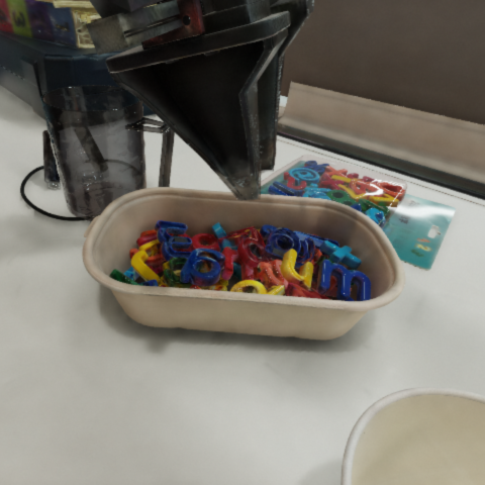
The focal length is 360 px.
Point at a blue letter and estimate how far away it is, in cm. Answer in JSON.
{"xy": [212, 262], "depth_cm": 22.6}
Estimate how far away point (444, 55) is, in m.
0.467
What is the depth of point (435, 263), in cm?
29.8
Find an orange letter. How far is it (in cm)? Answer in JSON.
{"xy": [269, 280], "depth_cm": 21.9}
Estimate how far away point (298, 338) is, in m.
0.225
